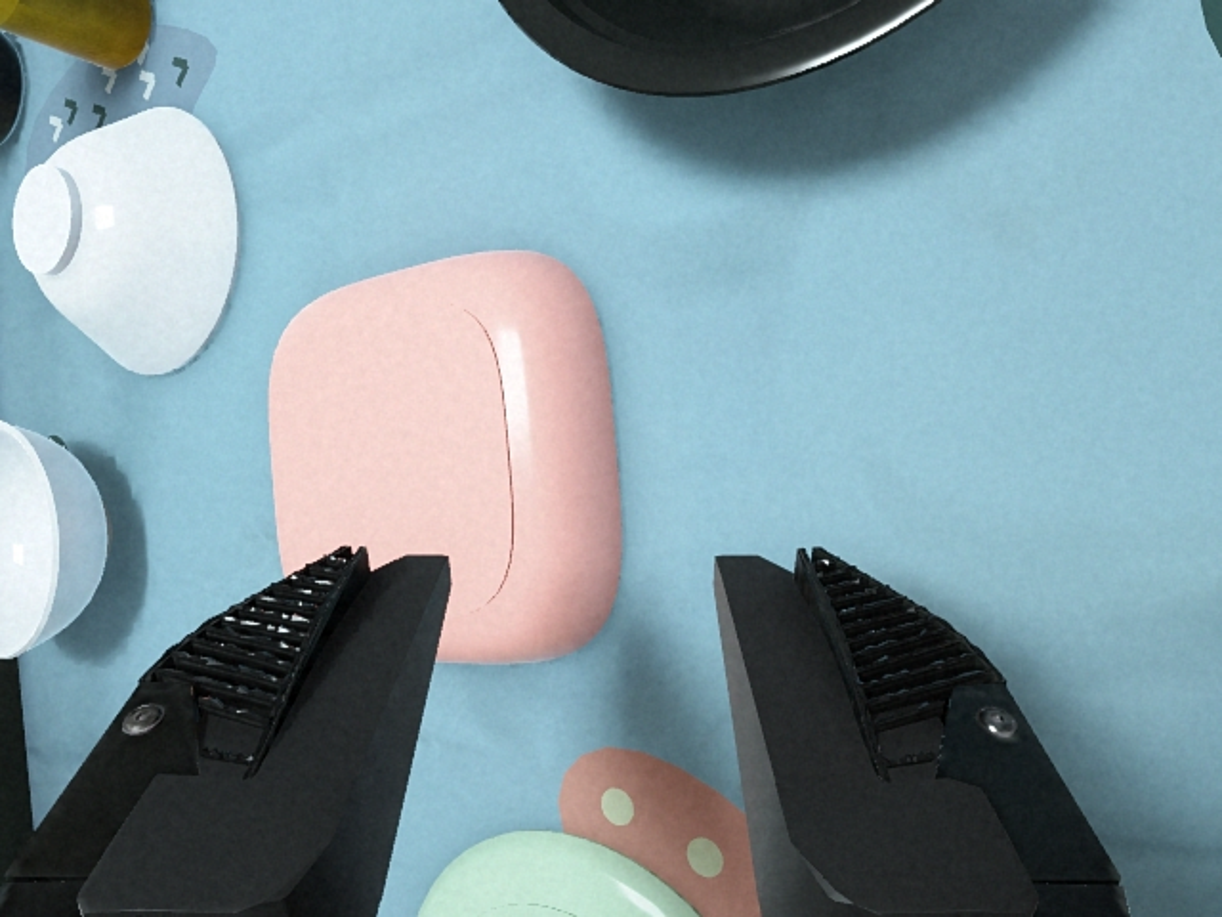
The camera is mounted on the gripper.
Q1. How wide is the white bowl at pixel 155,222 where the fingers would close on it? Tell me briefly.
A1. Looks like 3.4 inches.

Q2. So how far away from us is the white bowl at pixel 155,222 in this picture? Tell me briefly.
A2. Approximately 12.2 inches.

